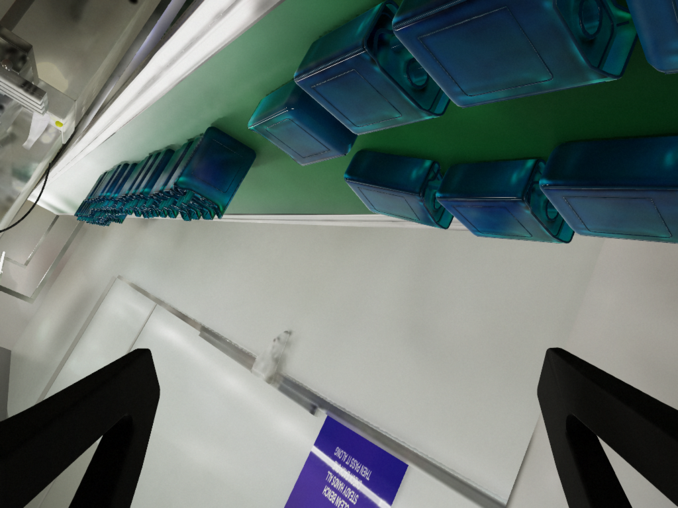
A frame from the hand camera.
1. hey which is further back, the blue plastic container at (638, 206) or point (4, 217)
Point (4, 217)
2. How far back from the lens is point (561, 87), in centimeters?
About 31.1 centimeters
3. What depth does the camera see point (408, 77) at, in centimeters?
About 39.6 centimeters
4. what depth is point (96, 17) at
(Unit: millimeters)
About 1103 millimeters
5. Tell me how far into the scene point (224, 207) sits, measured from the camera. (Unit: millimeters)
About 798 millimeters
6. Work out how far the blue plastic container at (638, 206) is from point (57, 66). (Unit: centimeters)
About 114.4 centimeters
